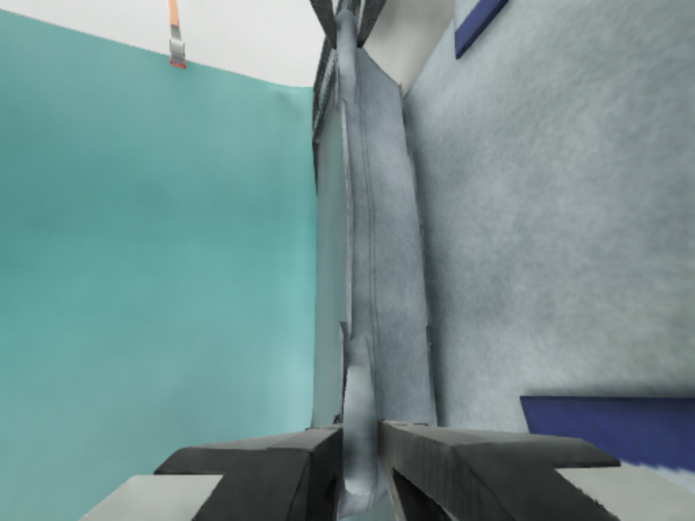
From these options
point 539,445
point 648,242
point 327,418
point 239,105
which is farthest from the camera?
point 239,105

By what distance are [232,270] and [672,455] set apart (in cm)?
61.8

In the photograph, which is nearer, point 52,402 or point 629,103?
point 629,103

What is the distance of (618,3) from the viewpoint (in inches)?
3.63

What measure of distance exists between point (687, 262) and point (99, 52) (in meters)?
0.984

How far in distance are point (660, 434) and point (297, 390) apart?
554 millimetres

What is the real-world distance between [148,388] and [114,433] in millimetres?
81

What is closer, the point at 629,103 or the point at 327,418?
the point at 629,103

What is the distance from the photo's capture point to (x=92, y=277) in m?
0.501

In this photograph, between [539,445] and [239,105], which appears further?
[239,105]

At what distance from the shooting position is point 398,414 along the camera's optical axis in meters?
0.135

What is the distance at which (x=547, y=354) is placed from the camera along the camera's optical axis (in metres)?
0.106

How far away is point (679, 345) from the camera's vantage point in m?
0.073

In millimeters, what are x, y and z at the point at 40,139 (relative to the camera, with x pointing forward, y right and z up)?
(525, -625, 247)

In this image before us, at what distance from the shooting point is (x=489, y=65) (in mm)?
146

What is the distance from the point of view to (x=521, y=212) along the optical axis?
0.121m

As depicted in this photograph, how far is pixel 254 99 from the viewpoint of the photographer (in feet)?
2.291

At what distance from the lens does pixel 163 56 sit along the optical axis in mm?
648

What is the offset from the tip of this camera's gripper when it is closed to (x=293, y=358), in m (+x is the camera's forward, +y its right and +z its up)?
(0.452, -0.122, -0.142)

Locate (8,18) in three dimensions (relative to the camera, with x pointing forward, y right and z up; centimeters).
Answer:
(55.9, -73.3, 52.4)

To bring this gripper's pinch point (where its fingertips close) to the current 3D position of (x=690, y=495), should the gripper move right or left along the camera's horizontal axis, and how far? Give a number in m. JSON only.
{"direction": "right", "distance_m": 0.039}

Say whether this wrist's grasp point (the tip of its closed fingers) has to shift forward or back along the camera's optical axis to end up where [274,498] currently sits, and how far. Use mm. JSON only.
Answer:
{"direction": "back", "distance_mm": 72}

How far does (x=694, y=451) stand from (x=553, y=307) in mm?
49

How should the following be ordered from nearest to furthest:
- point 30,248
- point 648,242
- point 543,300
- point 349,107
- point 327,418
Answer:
1. point 648,242
2. point 543,300
3. point 349,107
4. point 327,418
5. point 30,248

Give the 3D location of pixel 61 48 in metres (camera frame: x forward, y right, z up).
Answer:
(0.578, -0.639, 0.475)

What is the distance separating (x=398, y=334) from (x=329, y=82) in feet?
1.851

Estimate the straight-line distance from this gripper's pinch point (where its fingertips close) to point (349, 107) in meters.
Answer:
0.181
